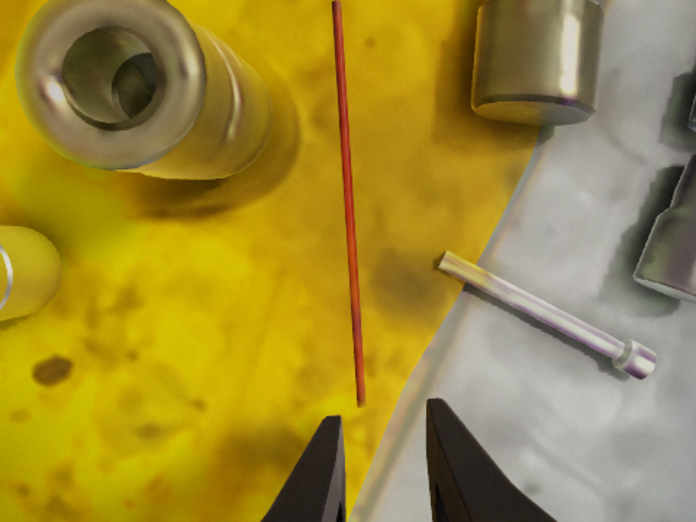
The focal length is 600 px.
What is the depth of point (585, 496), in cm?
16.2
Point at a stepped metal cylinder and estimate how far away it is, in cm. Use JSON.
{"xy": [690, 267], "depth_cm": 14.0}
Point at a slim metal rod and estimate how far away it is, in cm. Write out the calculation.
Pixel: (624, 351)
Opposite edges: (438, 261), (653, 368)
Apparent span = √((653 - 438)² + (368 - 261)²) = 240 px
True span ≈ 6.2 cm
Distance from the camera = focal length × true span / apparent span = 600 × 6.2 / 240 = 15.5 cm
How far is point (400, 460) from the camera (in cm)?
15.9
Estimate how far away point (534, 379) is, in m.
0.159
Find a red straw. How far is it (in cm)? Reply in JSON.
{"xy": [355, 313], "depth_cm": 15.2}
